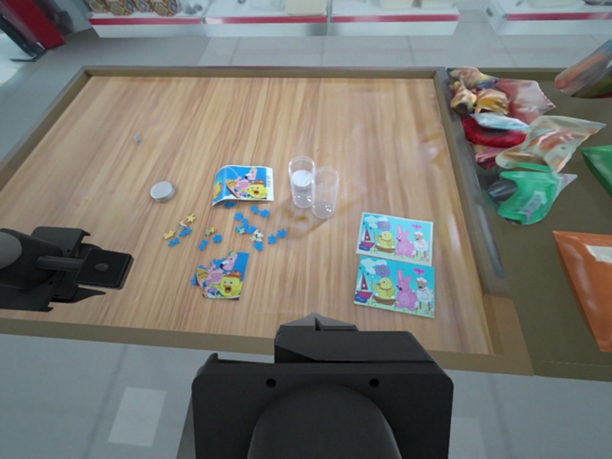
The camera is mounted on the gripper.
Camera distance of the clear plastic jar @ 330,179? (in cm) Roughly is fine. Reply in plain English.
The camera is separated from the clear plastic jar @ 330,179 by 48 centimetres.
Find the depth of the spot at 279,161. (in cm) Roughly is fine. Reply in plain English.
The estimated depth of the spot at 279,161 from the camera is 61 centimetres.
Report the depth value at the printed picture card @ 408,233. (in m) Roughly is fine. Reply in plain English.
The printed picture card @ 408,233 has a depth from the camera of 0.50 metres.
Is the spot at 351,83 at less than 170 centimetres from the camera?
Yep.
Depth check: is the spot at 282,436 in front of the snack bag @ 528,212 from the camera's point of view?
Yep.
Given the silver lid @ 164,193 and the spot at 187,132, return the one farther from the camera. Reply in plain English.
Given the silver lid @ 164,193 and the spot at 187,132, the farther one from the lens is the spot at 187,132.
